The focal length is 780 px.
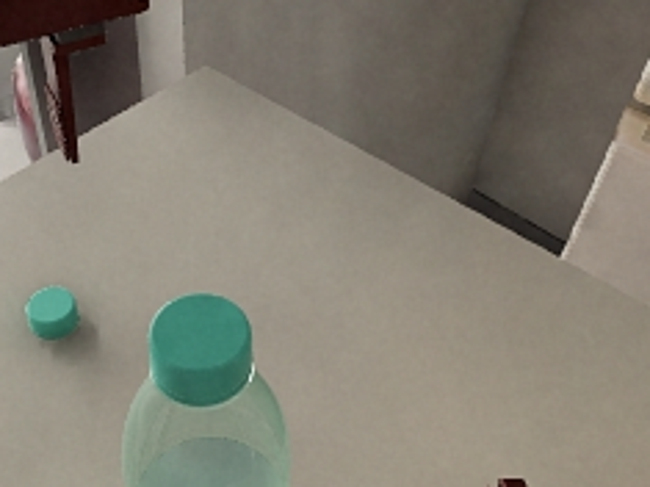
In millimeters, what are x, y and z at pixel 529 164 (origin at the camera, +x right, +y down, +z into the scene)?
(387, -155, 1562)

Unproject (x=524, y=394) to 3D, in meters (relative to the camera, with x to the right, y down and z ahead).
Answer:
(0.120, 0.092, 0.500)

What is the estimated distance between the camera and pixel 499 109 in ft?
5.068

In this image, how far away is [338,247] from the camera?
57.7 centimetres

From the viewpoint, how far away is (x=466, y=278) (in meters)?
0.566

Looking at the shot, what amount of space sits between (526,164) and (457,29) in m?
0.407

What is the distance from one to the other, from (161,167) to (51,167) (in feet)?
0.298

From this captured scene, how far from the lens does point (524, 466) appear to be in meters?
0.465

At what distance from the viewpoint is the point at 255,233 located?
580 mm

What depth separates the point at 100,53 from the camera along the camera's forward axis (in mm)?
854

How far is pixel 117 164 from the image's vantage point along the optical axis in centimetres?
62.3

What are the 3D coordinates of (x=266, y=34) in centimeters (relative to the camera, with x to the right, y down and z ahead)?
(-7.1, -24.4, 90.0)

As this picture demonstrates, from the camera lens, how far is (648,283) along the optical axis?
70.8cm

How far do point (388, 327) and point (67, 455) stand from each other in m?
0.220

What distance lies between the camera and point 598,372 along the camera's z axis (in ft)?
1.699

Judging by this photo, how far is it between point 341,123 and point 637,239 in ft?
1.762
